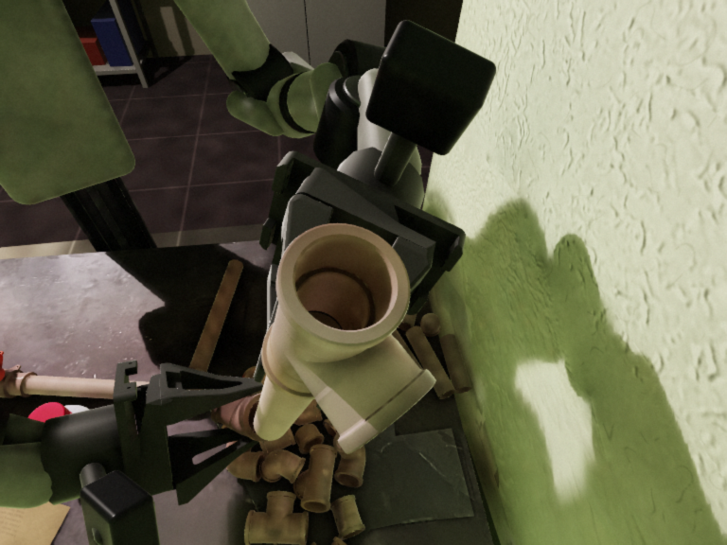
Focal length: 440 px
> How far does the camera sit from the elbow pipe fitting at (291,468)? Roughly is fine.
21 inches
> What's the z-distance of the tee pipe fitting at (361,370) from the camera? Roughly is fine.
5 inches
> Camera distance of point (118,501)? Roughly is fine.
9 inches
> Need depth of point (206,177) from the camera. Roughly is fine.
84 inches
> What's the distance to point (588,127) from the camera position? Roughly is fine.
13 inches
